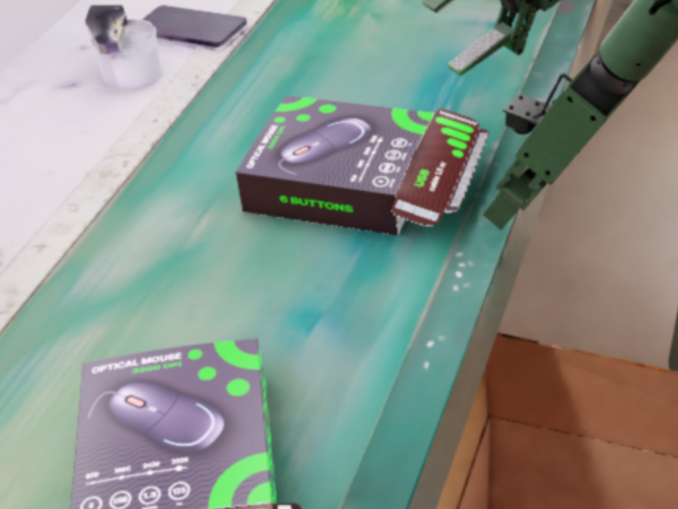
Camera distance of the white container at [141, 69], in m? -> 1.38m from the camera.
how about point [423, 115], is it farther than 0.8m from the camera -> yes
distance camera point [457, 405]
Report lengths in m. -> I'd say 0.99m.
If I'm looking through this camera, how far away is point [294, 479], in m? -> The camera is 0.89m from point [294, 479].
In this picture, how far from the camera is point [171, 145], in m? -> 1.29m or so.
Compute the depth of point [608, 265] in camera coordinates. Report lengths in m. -> Estimated at 2.20m.
If I'm looking through this camera, how far away is point [232, 140], in m? -> The depth is 1.29m.
How far is point [148, 484] from where the picture was taken, in m? -> 0.83m or so.
